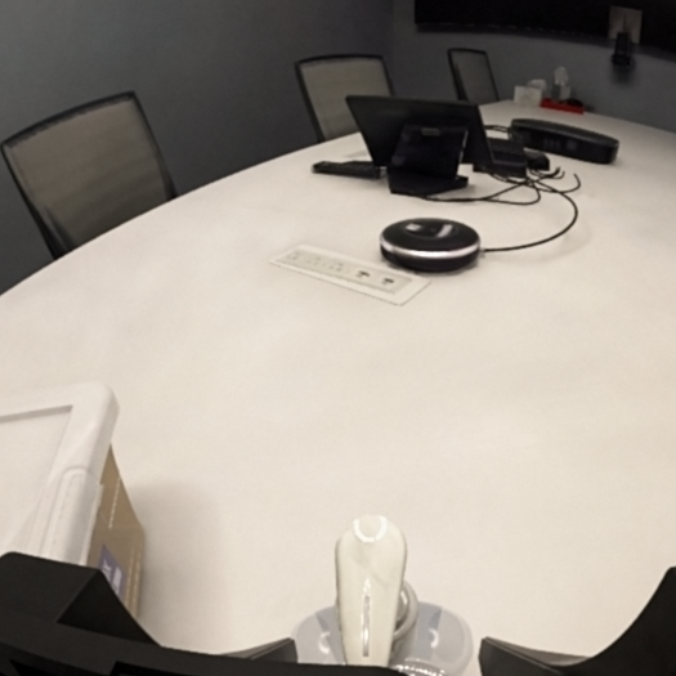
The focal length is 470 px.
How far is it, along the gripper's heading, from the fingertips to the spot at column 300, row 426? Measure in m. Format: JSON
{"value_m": 0.247}
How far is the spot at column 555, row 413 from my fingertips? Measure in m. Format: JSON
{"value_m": 0.293}
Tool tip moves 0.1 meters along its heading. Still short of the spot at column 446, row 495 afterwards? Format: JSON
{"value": true}
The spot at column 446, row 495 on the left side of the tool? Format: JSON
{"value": false}
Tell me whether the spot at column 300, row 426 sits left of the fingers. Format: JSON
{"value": true}
